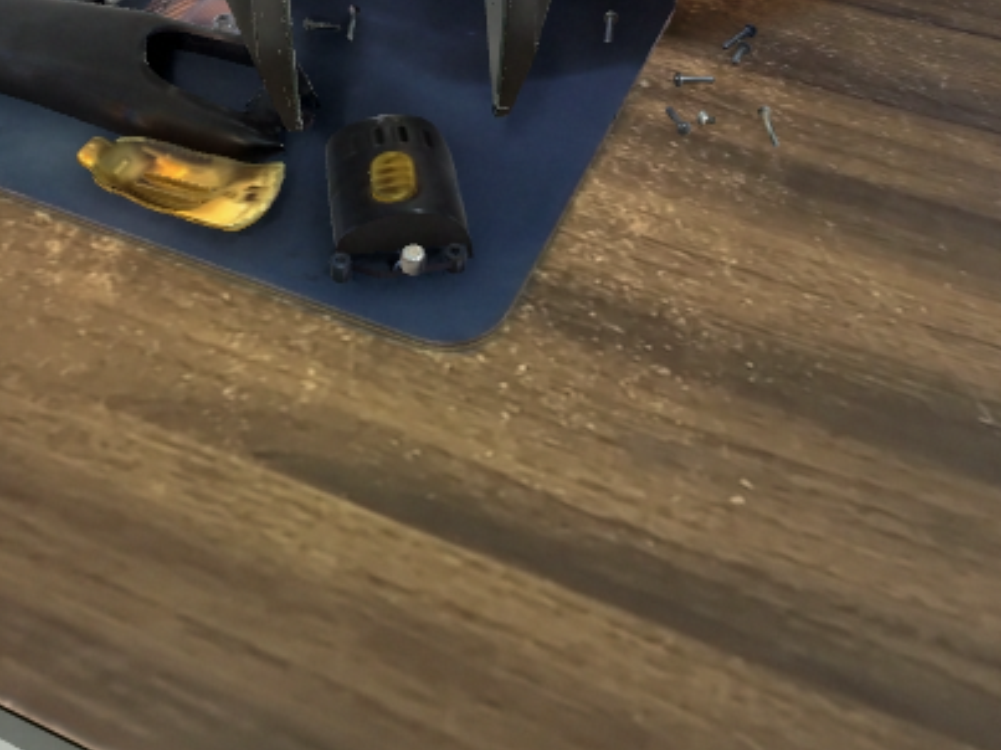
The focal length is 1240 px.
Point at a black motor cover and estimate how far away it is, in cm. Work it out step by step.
Pixel: (401, 229)
Edges: (330, 201), (459, 190)
Apparent span = sqrt((459 - 330)^2 + (201 - 190)^2) = 129 px
Real span ≈ 3.5 cm
Depth = focal length * real span / apparent span = 1240 * 3.5 / 129 = 33.6 cm
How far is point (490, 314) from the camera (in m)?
0.320
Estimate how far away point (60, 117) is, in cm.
37.2
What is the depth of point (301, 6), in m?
0.414
